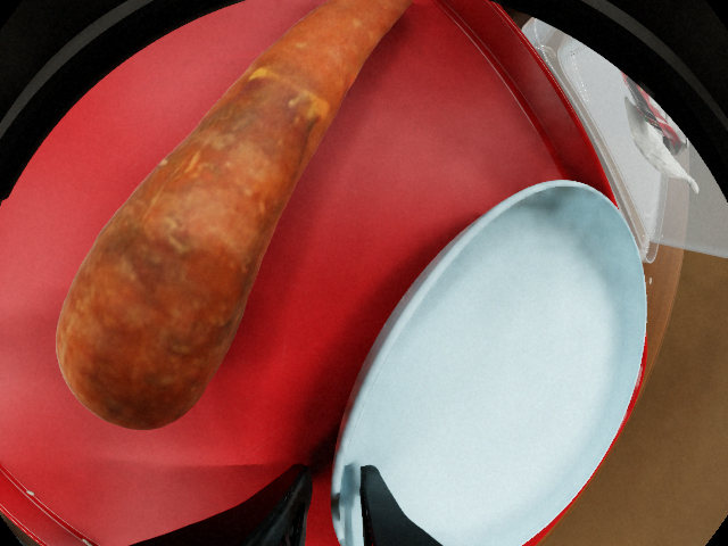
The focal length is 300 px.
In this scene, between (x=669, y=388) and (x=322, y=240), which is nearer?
(x=322, y=240)

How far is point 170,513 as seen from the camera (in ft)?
0.222

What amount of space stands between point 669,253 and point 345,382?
0.345 meters

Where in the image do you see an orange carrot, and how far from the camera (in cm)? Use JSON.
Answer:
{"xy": [127, 340], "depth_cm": 3.5}

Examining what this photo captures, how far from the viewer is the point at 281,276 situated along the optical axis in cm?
7.7

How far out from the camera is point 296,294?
7.8cm

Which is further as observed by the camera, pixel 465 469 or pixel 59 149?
pixel 465 469

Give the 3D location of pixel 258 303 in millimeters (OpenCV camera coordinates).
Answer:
(-28, 8, 75)

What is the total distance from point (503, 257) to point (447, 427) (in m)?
0.063

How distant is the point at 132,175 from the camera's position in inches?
2.39

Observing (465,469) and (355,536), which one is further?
(465,469)

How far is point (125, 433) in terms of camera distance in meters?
0.063

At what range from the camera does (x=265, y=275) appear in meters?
0.075

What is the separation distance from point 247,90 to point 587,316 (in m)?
0.164

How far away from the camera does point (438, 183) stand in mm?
90

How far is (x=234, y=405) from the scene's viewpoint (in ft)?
0.245

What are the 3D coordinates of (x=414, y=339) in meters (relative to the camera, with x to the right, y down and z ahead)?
(0.015, 0.020, 0.087)

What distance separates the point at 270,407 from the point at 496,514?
143 millimetres
